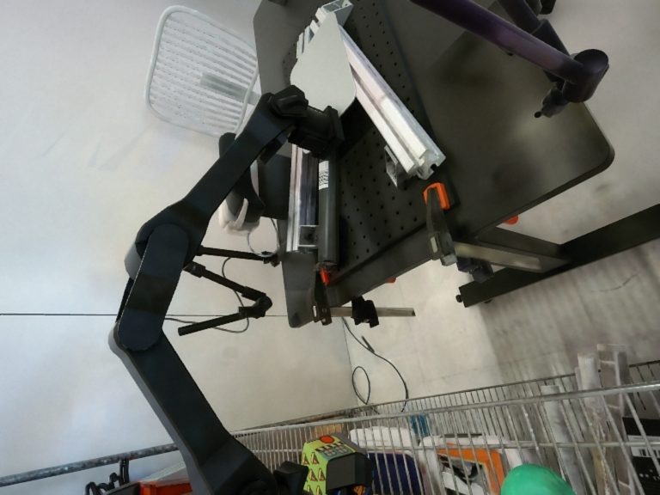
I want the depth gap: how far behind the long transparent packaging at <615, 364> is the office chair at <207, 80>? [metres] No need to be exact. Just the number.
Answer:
0.85
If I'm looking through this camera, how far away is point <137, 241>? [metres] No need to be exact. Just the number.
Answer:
0.34
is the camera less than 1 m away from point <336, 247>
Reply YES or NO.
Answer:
YES
